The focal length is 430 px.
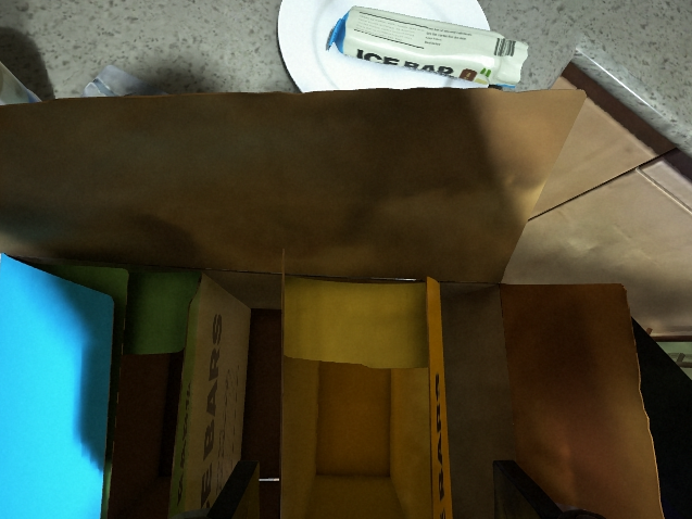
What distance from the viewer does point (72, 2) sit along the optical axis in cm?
40.4

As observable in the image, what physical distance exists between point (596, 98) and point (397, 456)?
0.511 meters

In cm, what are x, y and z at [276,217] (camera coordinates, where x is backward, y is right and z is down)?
(-14.8, -2.4, -1.4)

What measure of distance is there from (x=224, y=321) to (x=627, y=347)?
0.608ft

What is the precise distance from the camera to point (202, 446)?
0.619ft

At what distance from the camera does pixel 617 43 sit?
19.72 inches

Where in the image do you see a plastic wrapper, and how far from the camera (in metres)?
(394, 45), 0.406 metres

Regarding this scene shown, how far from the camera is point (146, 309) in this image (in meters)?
0.167

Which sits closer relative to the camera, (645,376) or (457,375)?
(457,375)

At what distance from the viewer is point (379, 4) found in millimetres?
452

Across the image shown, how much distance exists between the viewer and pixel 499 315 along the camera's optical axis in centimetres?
19.3

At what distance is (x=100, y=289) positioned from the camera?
0.157 metres

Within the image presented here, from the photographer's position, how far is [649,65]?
0.502 metres

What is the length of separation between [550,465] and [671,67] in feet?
1.810

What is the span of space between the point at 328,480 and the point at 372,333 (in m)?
0.226

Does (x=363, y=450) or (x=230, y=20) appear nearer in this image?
(x=363, y=450)

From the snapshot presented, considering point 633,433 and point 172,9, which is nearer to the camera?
point 633,433

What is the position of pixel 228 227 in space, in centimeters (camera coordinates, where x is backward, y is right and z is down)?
(-14.9, -4.1, -1.1)
